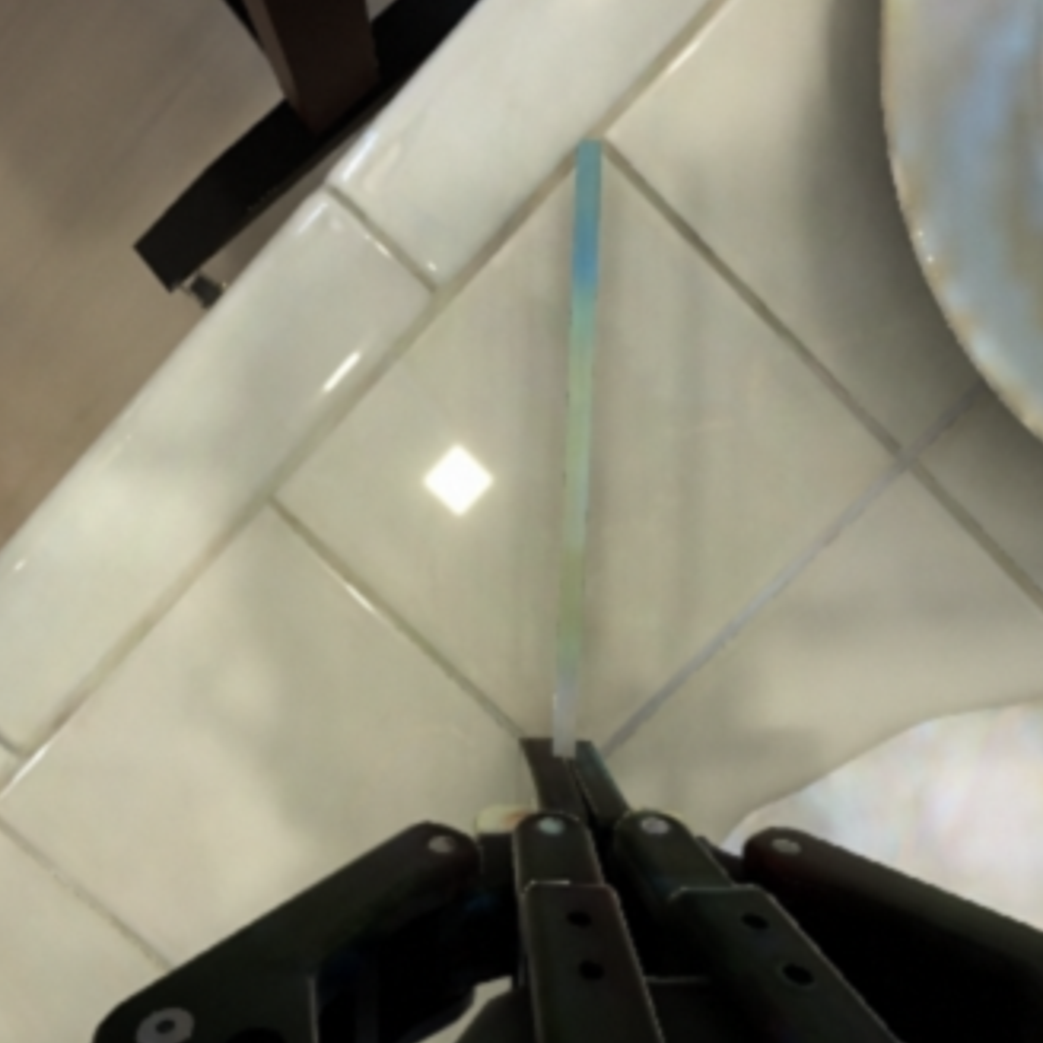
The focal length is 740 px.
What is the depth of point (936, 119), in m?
0.14
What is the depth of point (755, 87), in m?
0.17
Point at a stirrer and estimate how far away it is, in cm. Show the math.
Location: (583, 443)
Edges: (564, 759), (590, 140)
Size in pixels = √((590 - 564)² + (759 - 140)²) = 620 px
Actual size ≈ 12.0 cm
Depth = focal length × actual size / size in pixels = 740 × 12.0 / 620 = 14.3 cm
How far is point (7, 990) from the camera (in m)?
0.20
